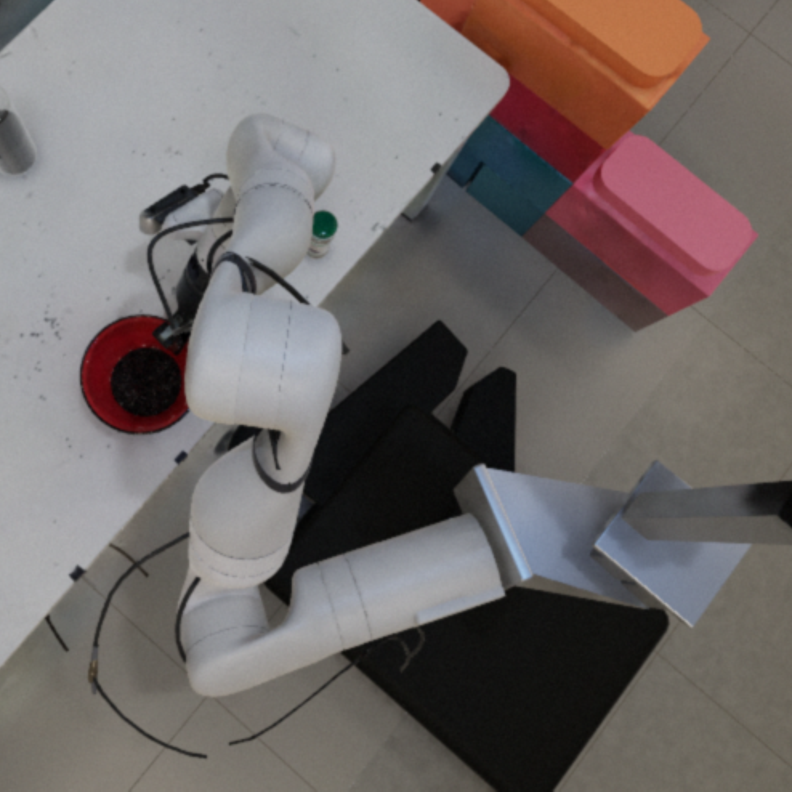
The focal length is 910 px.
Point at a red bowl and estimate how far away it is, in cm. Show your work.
Pixel: (117, 335)
Endpoints: (133, 315), (136, 434)
Size in pixels = √((136 − 133)² + (434 − 315)²) = 119 px
Physical size ≈ 15.4 cm
Distance from the camera = focal length × physical size ÷ size in pixels = 910 × 15.4 ÷ 119 = 117.8 cm
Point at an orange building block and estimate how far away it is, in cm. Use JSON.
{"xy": [602, 69], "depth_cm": 131.0}
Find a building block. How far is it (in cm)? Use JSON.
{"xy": [537, 122], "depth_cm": 152.1}
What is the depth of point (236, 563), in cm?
76.0
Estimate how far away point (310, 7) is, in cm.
136.7
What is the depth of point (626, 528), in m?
0.81
